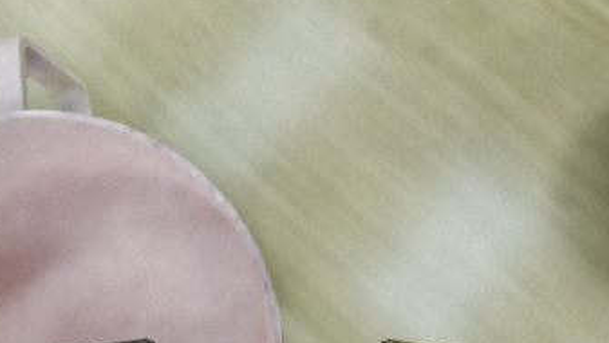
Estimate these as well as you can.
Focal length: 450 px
The estimated distance from the surface at (x=373, y=259) to the surface at (x=288, y=150) is 6 centimeters.
Measured in 3D, the distance from the surface at (x=514, y=210) to the surface at (x=362, y=194) is 7 centimeters.
The actual distance between the surface at (x=411, y=250) and the surface at (x=145, y=212) is close to 12 centimeters.
The surface at (x=145, y=212) is at a depth of 19 centimeters.
The surface at (x=411, y=250) is at a depth of 20 centimeters.
From the lens, the surface at (x=167, y=208) is about 19 centimeters away.
From the viewpoint of this photo, the surface at (x=362, y=194) is 20 centimeters away.
